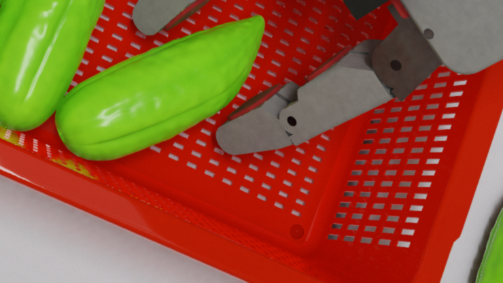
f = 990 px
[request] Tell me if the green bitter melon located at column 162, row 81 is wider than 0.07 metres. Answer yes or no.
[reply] No
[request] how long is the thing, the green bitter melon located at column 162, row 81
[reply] About 0.120 metres
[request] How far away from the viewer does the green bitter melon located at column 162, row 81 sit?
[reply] About 0.535 metres
